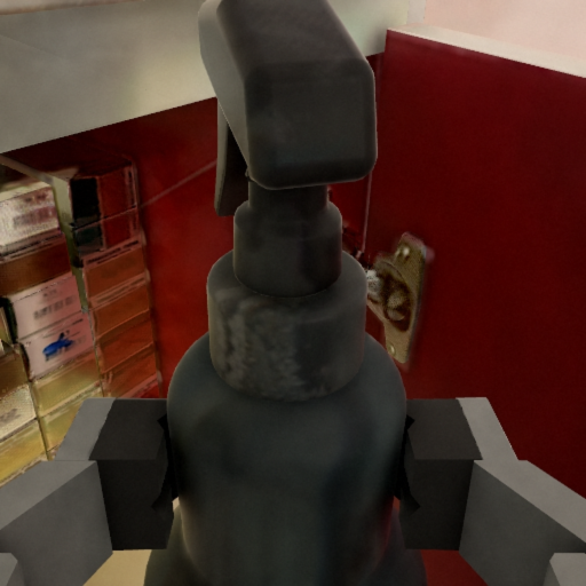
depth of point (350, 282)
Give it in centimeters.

8.5

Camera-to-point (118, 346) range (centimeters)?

42.6

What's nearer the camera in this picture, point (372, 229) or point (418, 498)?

point (418, 498)

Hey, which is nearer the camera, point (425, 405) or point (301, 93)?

point (301, 93)

